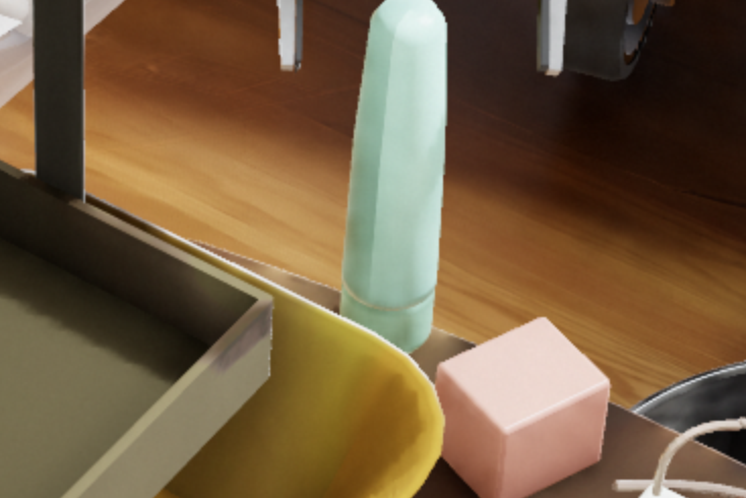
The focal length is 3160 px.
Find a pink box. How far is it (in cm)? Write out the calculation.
Location: (533, 442)
Endpoints: (487, 341), (555, 481)
Size in the image = √((555 - 487)² + (481 - 341)²) = 156 px
Physical size ≈ 5.6 cm
Depth = focal length × physical size / size in the image = 3160 × 5.6 / 156 = 113.4 cm
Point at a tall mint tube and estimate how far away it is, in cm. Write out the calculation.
Location: (397, 289)
Endpoints: (351, 168), (442, 175)
Size in the image = √((442 - 351)² + (175 - 168)²) = 91 px
Physical size ≈ 3.3 cm
Depth = focal length × physical size / size in the image = 3160 × 3.3 / 91 = 114.6 cm
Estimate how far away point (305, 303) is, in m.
1.09
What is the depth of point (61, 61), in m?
1.05
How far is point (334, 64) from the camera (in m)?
2.03
